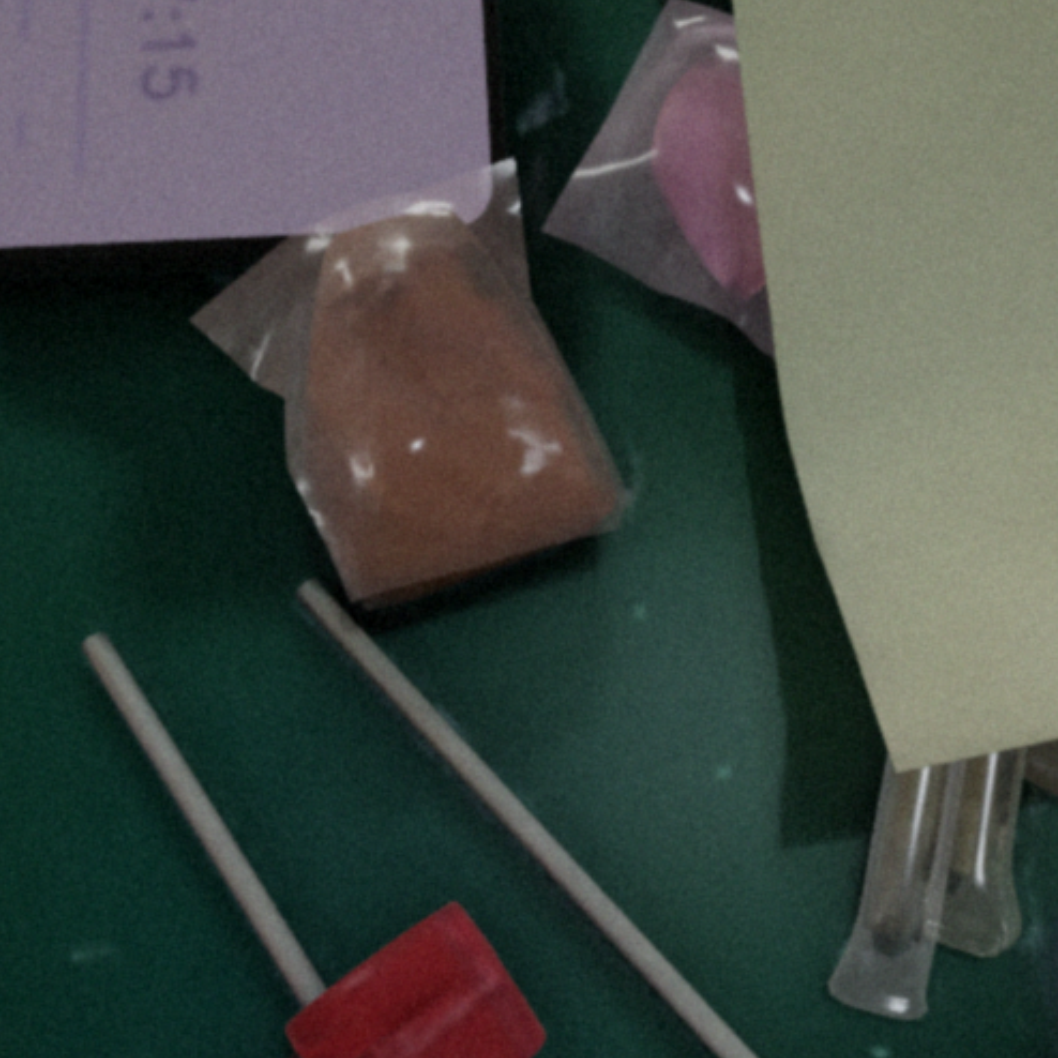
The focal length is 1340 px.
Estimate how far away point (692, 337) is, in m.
0.25
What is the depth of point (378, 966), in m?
0.19
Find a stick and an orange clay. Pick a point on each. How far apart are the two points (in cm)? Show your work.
Stick: at (228, 851), depth: about 22.0 cm
Orange clay: at (472, 422), depth: about 21.7 cm
Offset in the image plane: about 8.1 cm
Depth offset = 22.0 - 21.7 = 0.3 cm
Distance = sqrt(offset in the image plane^2 + depth offset^2) = sqrt(8.1^2 + 0.3^2) = 8.1 cm
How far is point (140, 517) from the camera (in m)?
0.24
